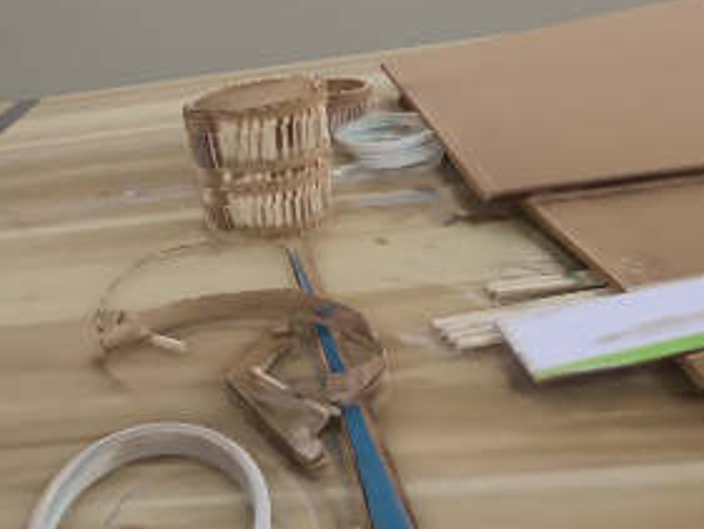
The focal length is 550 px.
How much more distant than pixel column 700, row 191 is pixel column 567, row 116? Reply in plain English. Roughly 4.0 in.
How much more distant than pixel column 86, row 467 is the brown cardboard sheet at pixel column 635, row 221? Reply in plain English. Roughly 6.7 in.
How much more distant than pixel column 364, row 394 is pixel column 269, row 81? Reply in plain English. Roughly 6.6 in.
